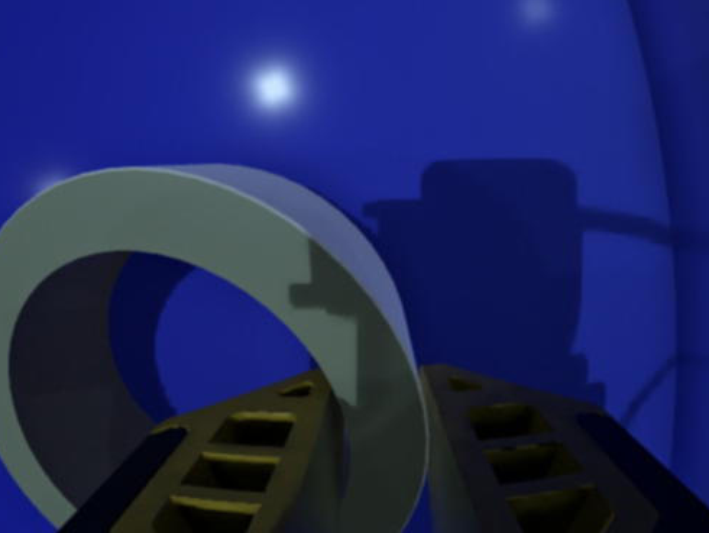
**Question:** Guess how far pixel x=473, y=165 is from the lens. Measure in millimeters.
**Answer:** Estimated at 126 millimeters.

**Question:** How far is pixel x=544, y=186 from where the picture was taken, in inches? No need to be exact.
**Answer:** I'd estimate 5 inches.

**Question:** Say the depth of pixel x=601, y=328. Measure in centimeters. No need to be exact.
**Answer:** 14 centimeters or so.

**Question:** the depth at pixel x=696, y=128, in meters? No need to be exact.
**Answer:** It's roughly 0.10 meters from the lens.

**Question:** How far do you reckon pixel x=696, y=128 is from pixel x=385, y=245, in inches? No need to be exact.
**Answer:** My estimate is 4 inches.

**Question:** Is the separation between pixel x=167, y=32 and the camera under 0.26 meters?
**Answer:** Yes.

